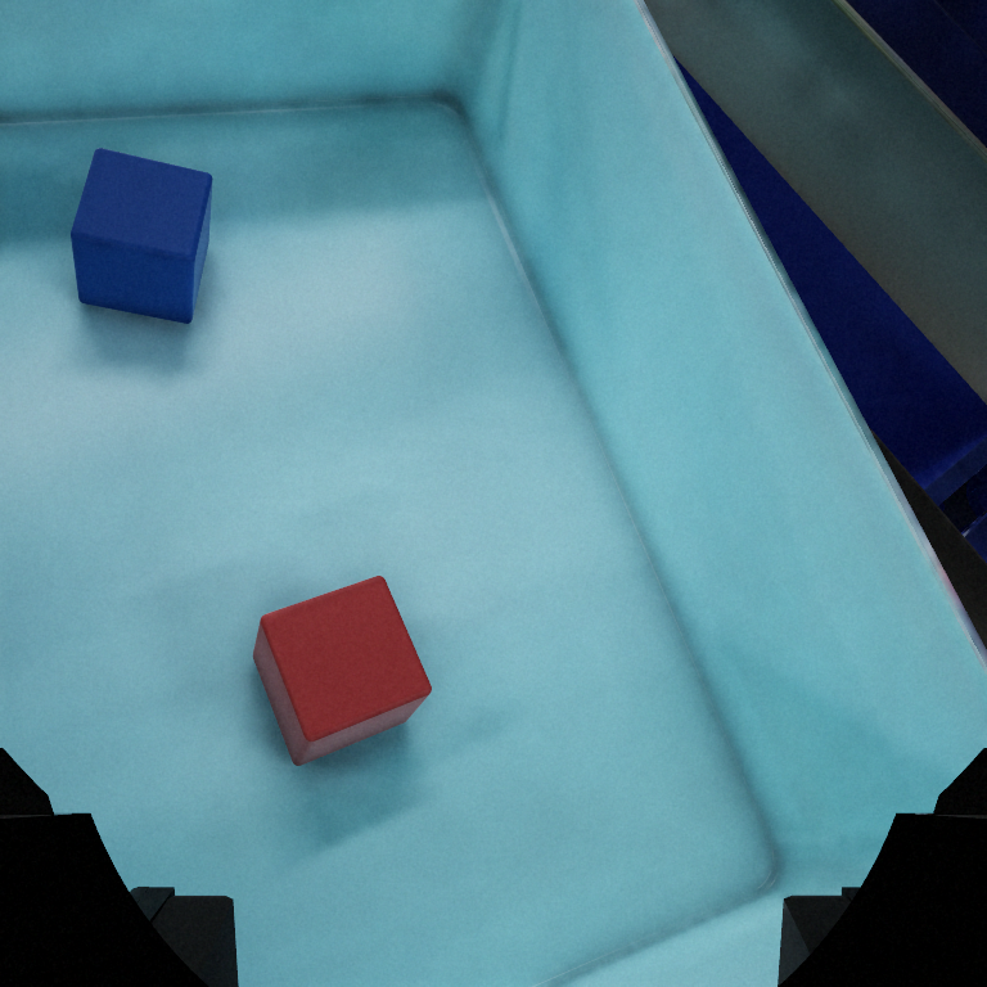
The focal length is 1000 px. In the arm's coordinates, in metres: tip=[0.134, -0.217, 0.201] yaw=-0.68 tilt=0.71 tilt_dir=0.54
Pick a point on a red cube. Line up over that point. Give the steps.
Red cube: pixel (345, 640)
Where the gripper would land: (348, 949)
Gap right in the picture ≈ -0.011 m
Gap up in the picture ≈ 0.069 m
Picture right, in the arm's axes = (cos(yaw), sin(yaw)) = (cos(-0.68), sin(-0.68)) = (0.778, -0.629)
Picture up, in the arm's axes = (-sin(yaw), cos(yaw)) = (0.629, 0.778)
Move = gap right × picture right + gap up × picture up = -0.011 × (0.778, -0.629) + 0.069 × (0.629, 0.778) = (0.035, 0.061) m
New position = tip + move = (0.134, -0.217) + (0.035, 0.061) = (0.169, -0.156) m
Length of the move = √(0.035² + 0.061²) = 0.070 m
Lined up before moving (within 0.02 m)? 0.070 ≥ 0.02, so no
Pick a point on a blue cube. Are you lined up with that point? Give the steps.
Blue cube: pixel (144, 215)
Where the gripper would land: (348, 949)
Gap right in the picture ≈ -0.076 m
Gap up in the picture ≈ 0.191 m
Picture right, in the arm's axes = (cos(yaw), sin(yaw)) = (cos(-0.68), sin(-0.68)) = (0.778, -0.629)
Picture up, in the arm's axes = (-sin(yaw), cos(yaw)) = (0.629, 0.778)
Move = gap right × picture right + gap up × picture up = -0.076 × (0.778, -0.629) + 0.191 × (0.629, 0.778) = (0.061, 0.196) m
New position = tip + move = (0.134, -0.217) + (0.061, 0.196) = (0.195, -0.021) m
Length of the move = √(0.061² + 0.196²) = 0.205 m
Lined up (within 0.02 m)? 0.205 ≥ 0.02, so no
